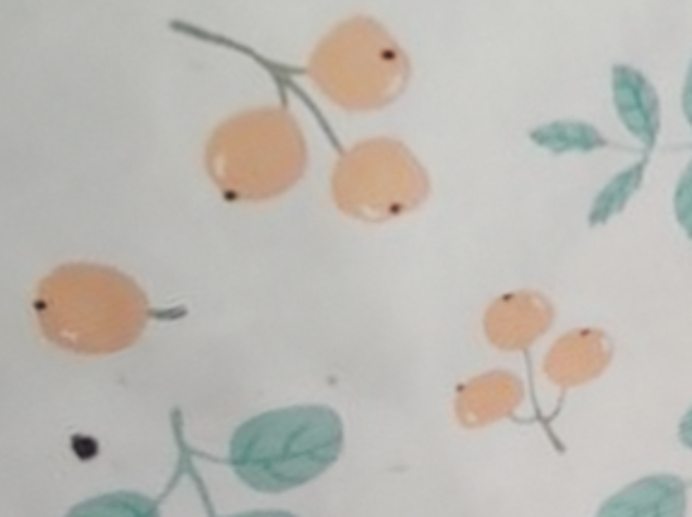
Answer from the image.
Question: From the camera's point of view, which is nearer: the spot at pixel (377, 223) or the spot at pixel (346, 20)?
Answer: The spot at pixel (346, 20)

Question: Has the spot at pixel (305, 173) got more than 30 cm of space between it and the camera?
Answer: Nope

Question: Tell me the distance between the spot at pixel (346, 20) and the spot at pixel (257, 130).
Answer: 3 cm

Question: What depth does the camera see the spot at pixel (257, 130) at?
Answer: 12 cm

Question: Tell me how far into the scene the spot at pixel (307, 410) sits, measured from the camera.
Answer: 15 cm

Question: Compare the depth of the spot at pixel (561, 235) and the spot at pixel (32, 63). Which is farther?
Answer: The spot at pixel (561, 235)

